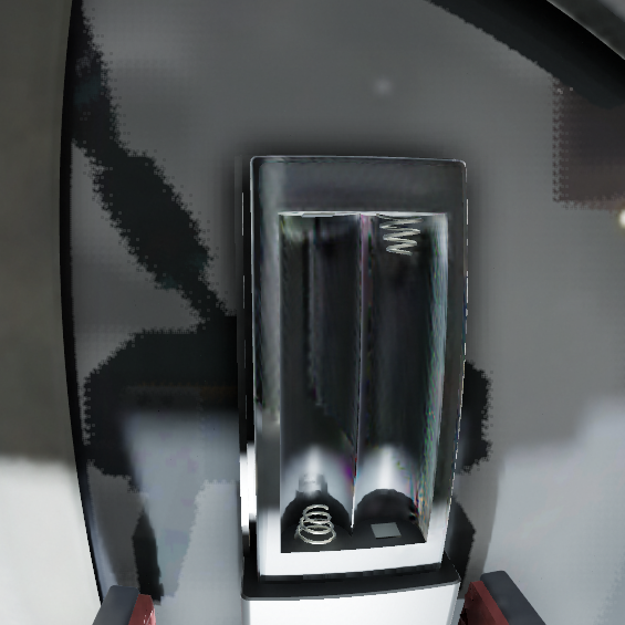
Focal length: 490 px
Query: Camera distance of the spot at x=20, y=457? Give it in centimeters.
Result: It's about 7.3 centimeters away.
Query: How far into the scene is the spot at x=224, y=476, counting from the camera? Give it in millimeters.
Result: Approximately 80 millimeters.
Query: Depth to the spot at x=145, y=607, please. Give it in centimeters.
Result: The spot at x=145, y=607 sits about 6.8 centimeters away.
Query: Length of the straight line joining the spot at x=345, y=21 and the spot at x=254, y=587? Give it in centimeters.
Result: About 9.0 centimeters, straight-line.
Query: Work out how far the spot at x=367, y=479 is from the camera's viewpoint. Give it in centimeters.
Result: Somewhere near 7.5 centimeters.
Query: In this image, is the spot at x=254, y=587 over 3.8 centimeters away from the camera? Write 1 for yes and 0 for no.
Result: 1
